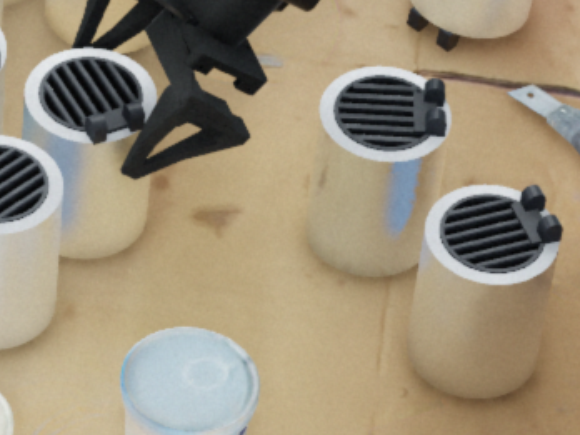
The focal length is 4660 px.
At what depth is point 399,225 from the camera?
295.4cm

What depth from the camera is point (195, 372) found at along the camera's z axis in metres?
2.82

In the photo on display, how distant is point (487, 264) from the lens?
2853 millimetres

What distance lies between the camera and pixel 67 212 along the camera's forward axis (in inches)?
115.95

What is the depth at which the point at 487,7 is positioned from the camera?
3109mm

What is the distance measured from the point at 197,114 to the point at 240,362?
0.513 ft

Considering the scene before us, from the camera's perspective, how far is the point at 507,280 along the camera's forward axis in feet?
9.34

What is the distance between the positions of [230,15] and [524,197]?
0.699 ft

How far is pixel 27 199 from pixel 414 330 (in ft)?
0.86

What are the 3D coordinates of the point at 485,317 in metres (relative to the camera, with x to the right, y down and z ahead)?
(0.120, 0.061, 2.867)

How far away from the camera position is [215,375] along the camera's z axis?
2.82 m

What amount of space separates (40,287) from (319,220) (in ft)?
0.64

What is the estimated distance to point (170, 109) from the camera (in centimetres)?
285.3

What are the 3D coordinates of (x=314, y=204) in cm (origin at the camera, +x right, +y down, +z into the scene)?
(1.5, -0.9, 297.4)

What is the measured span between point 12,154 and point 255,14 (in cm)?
17.4

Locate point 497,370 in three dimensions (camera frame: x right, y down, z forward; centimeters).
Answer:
(12.9, 9.6, 290.6)

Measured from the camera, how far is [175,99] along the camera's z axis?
2851 millimetres

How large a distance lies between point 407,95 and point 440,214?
0.343 ft
